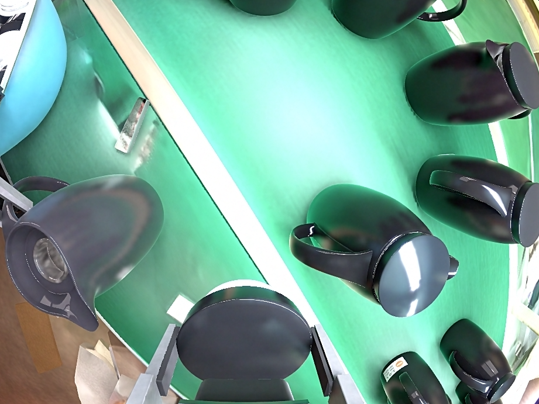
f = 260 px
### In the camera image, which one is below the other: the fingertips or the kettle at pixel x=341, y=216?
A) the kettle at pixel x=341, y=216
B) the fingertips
B) the fingertips

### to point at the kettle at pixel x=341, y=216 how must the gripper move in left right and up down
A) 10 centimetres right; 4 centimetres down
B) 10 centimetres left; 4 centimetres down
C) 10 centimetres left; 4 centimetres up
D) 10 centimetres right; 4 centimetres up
D) 10 centimetres right; 4 centimetres up

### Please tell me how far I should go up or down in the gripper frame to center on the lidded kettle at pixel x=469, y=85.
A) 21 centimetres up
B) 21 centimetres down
A) 21 centimetres up

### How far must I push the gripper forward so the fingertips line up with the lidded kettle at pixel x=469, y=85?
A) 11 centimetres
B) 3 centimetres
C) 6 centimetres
A) 11 centimetres

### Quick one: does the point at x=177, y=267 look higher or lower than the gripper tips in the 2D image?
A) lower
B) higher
B) higher

